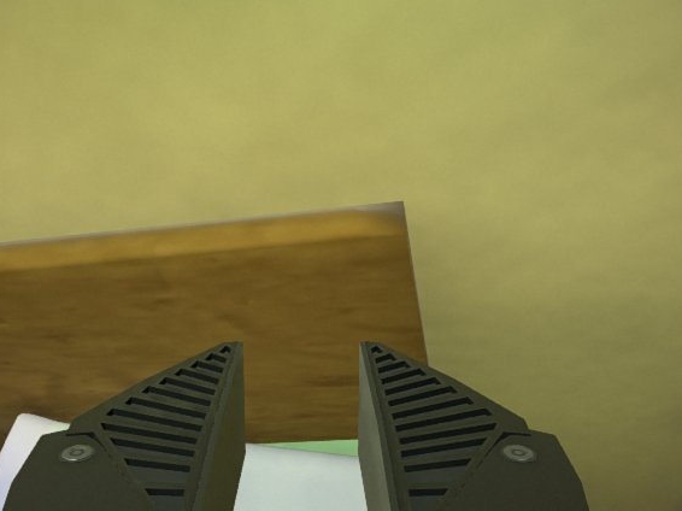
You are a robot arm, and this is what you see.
**Question:** Which side would I find the spot at <248, 499> on relative to my fingers, left or right?
**Answer:** left

**Question:** How far are the tips of the gripper jaws from the spot at <353, 462>?
**Answer:** 0.202 m

**Question:** Distance from the jaw tips to the spot at <248, 499> along the approach axis?
**Answer:** 0.164 m

**Question:** how far away is the spot at <262, 495> from the camera in this shot
**Answer:** 0.352 m

**Question:** how much left or right till im lined up with the spot at <262, 495>
**Answer:** left 0.021 m

